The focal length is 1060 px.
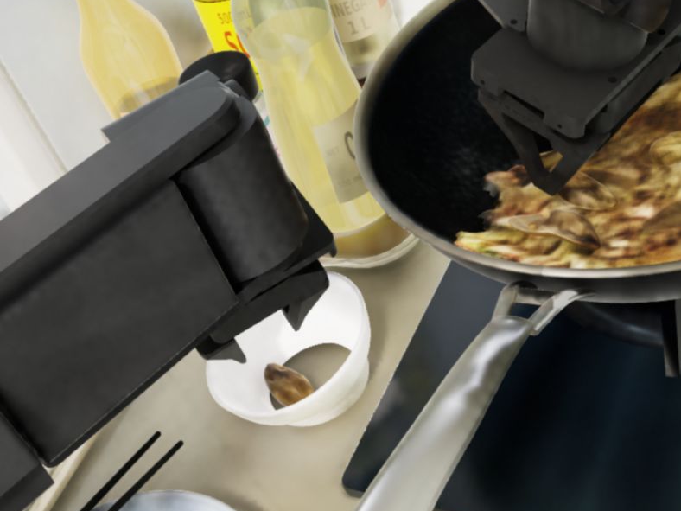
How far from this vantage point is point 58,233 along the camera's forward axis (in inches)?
15.38

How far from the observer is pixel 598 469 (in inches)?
22.92

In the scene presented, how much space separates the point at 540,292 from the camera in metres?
0.488

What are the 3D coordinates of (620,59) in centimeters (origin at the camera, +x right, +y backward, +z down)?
(12.9, -49.1, -9.1)

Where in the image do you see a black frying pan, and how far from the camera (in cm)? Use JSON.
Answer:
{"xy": [429, 169], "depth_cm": 66.1}

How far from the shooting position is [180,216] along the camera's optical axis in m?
0.413

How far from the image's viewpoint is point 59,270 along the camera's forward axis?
0.387 metres

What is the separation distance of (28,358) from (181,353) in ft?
0.230

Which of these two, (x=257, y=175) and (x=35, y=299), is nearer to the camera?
(x=35, y=299)

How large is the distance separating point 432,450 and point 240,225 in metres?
0.120

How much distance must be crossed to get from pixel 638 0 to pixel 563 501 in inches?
10.63

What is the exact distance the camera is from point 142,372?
1.365 ft

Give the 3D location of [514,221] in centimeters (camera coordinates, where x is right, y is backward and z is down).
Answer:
(10.3, -63.0, -2.0)

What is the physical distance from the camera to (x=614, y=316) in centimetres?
64.1

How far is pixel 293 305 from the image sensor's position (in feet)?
2.003

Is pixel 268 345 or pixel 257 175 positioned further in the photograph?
pixel 268 345

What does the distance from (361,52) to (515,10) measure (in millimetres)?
444

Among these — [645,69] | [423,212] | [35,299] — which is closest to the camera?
[35,299]
